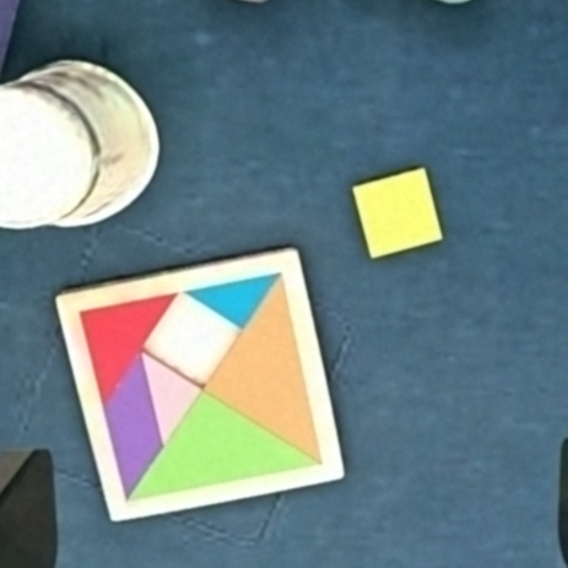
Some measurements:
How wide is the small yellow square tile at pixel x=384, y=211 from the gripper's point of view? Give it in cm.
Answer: 3.5 centimetres
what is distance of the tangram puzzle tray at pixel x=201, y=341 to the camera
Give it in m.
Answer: 0.425 metres
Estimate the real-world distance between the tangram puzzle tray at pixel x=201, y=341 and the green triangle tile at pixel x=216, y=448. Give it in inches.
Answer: 2.1 inches
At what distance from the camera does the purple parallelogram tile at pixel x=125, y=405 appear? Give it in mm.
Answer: 423 millimetres
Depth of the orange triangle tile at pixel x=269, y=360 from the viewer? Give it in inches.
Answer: 16.6 inches
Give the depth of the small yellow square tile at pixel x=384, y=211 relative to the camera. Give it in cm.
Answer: 41.3 centimetres
